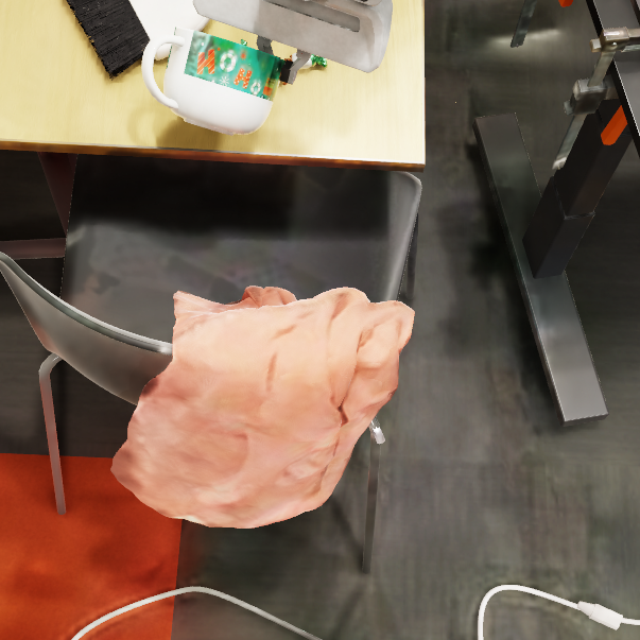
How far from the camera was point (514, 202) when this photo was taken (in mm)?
2030

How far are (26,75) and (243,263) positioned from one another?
0.387 metres

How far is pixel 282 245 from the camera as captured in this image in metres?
1.555

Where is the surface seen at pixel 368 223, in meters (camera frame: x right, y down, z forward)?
(0.067, -0.132, 1.551)

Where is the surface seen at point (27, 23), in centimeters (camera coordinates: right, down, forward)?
(-34.6, -34.8, 134.8)

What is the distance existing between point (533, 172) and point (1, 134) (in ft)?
3.535

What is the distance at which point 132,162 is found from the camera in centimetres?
156.3

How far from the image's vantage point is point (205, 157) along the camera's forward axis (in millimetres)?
1303

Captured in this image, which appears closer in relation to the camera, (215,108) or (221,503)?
(215,108)

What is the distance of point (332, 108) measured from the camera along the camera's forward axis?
4.351 ft

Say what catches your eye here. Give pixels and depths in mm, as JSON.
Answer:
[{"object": "white mug", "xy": [239, 72], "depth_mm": 1153}]

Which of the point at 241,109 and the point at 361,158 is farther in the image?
the point at 361,158

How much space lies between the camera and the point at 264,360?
108.5cm

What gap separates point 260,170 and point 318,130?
0.937 feet

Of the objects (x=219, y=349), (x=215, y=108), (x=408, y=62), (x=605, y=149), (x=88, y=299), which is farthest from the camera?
(x=605, y=149)

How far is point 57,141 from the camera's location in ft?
4.217

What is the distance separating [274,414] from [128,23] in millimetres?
511

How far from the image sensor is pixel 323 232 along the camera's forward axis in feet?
5.106
